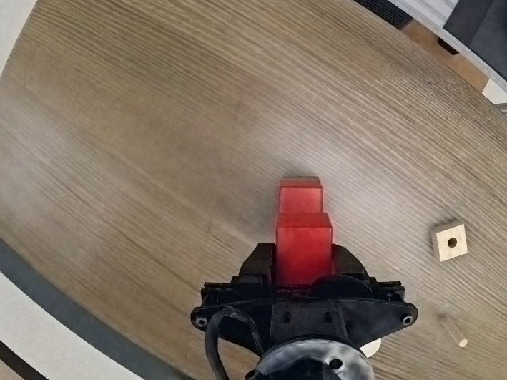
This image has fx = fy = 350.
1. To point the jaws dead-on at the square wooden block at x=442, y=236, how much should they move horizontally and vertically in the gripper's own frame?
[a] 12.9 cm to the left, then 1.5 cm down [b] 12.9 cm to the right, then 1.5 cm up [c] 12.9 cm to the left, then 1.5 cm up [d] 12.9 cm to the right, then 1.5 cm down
d
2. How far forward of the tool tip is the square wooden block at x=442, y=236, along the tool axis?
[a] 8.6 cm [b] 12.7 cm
a
